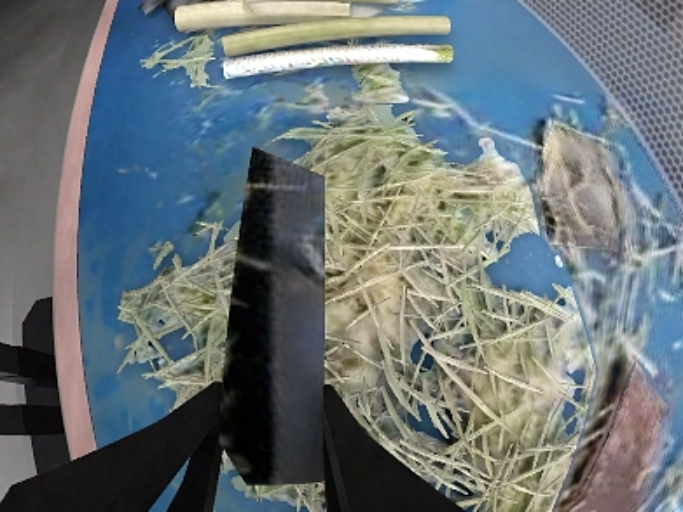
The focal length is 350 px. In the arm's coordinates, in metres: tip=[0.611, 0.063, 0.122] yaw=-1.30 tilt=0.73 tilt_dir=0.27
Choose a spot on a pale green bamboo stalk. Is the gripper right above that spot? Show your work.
Pale green bamboo stalk: at (395, 27)
Spot straight below the gripper: (289, 395)
Gap right in the image ≈ 0.096 m
Gap up in the image ≈ 0.321 m
Image right, in the arm's axes = (cos(yaw), sin(yaw)) = (cos(-1.30), sin(-1.30)) = (0.267, -0.964)
Image up, in the arm's axes = (-sin(yaw), cos(yaw)) = (0.964, 0.267)
Move = gap right * image right + gap up * image up = 0.096 * (0.267, -0.964) + 0.321 * (0.964, 0.267) = (0.335, -0.007) m
New position = tip + move = (0.611, 0.063) + (0.335, -0.007) = (0.946, 0.056) m
Length of the move = sqrt(0.335^2 + (-0.007)^2) = 0.335 m
Lined up (within 0.02 m)? 0.335 >= 0.02, so no
